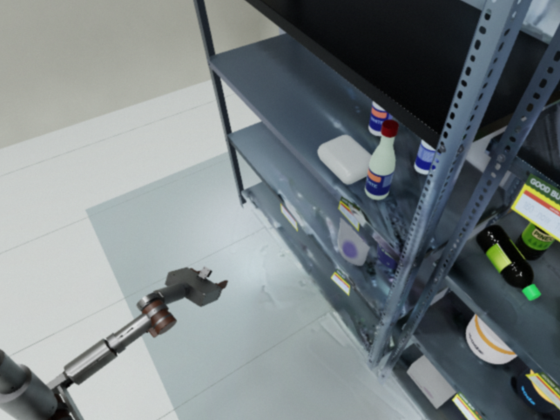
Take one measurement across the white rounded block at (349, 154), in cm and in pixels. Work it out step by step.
Physical size ≈ 11.9 cm
Opposite edges: (332, 172), (360, 144)
Apparent size = √((360 - 332)² + (172 - 144)²) = 40 px
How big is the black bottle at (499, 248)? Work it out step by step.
Physical size ≈ 16.4 cm
Opposite edges: (484, 228), (527, 286)
Apparent size = √((527 - 484)² + (286 - 228)²) = 72 px
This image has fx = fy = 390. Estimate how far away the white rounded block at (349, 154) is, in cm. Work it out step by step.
Distance from the camera = focal length · physical size / apparent size = 390 · 11.9 / 40 = 116.0 cm
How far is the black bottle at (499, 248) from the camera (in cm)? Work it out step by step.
Distance from the camera = focal length · physical size / apparent size = 390 · 16.4 / 72 = 88.8 cm
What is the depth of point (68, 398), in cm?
88.8
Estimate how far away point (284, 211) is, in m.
1.613
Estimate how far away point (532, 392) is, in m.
1.070
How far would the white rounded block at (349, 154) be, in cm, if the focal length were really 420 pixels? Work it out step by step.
Distance from the camera = focal length · physical size / apparent size = 420 · 11.9 / 40 = 125.0 cm
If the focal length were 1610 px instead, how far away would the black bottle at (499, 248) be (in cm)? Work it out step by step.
Distance from the camera = focal length · physical size / apparent size = 1610 · 16.4 / 72 = 366.7 cm
